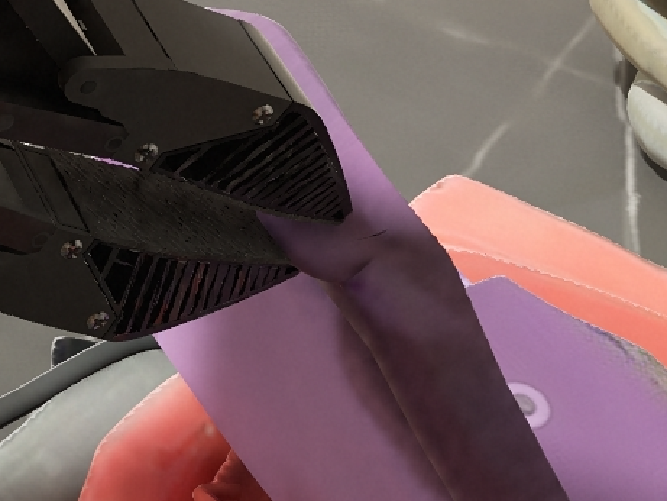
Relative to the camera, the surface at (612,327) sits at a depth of 642mm.
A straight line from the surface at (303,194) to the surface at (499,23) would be 519mm long.
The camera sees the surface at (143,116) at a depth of 364mm.
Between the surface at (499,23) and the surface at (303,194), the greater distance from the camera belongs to the surface at (499,23).
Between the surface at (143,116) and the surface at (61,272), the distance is 40mm.
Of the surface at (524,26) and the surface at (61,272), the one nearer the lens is the surface at (61,272).
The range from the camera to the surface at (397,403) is 442mm.
